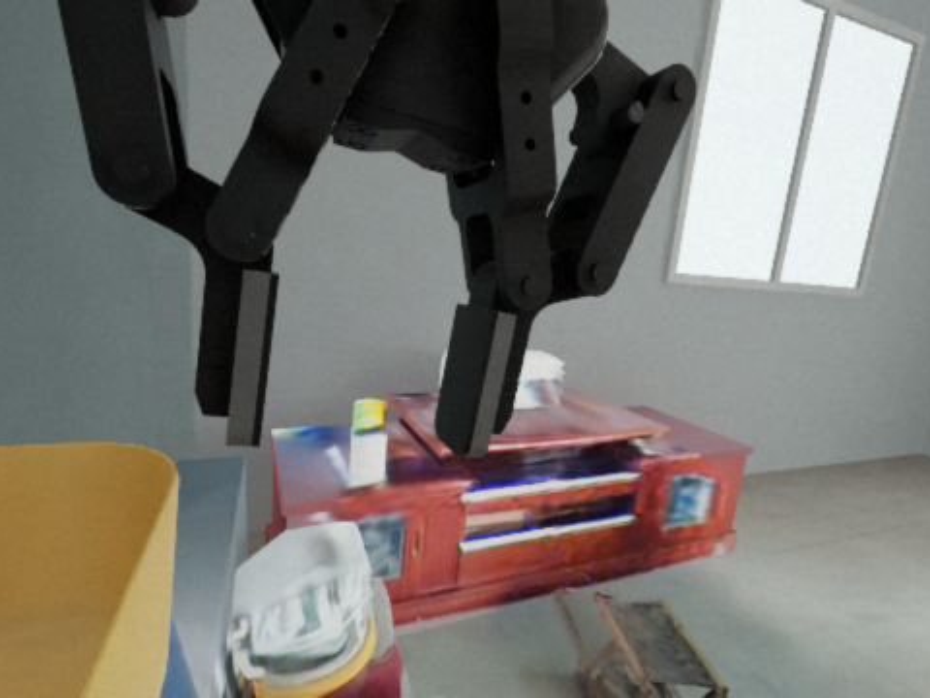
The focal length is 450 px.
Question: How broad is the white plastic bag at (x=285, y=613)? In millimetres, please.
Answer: ~231 millimeters

